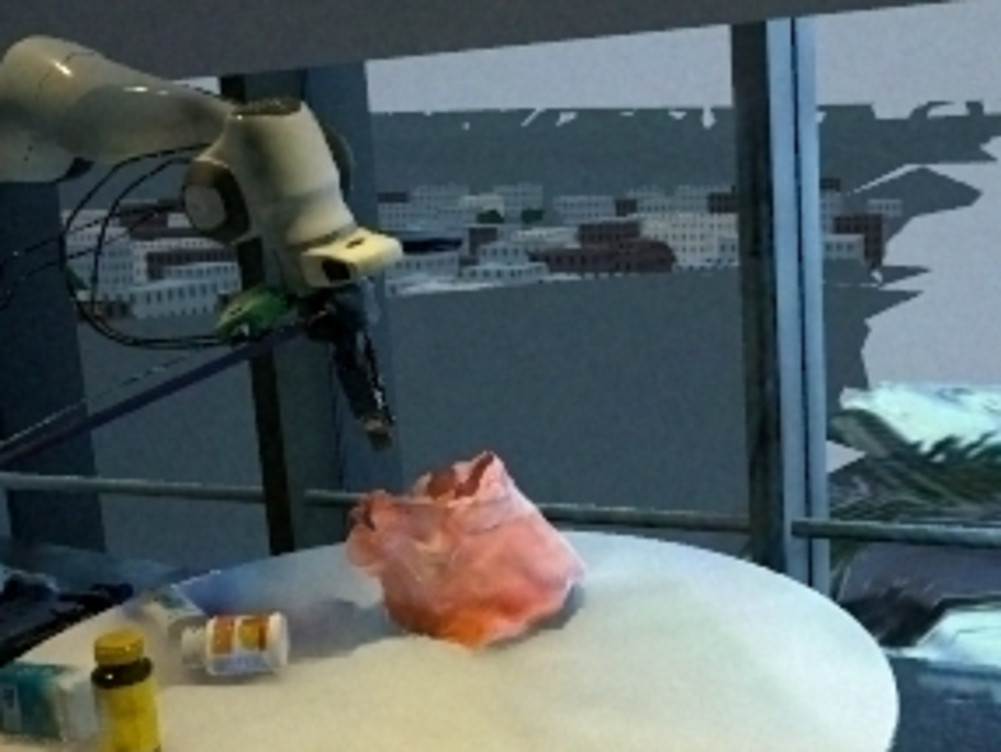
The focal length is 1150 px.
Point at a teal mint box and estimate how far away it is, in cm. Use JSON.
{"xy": [36, 711], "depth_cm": 101.7}
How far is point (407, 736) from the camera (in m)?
1.02
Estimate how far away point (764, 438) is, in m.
1.93
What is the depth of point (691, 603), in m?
1.31
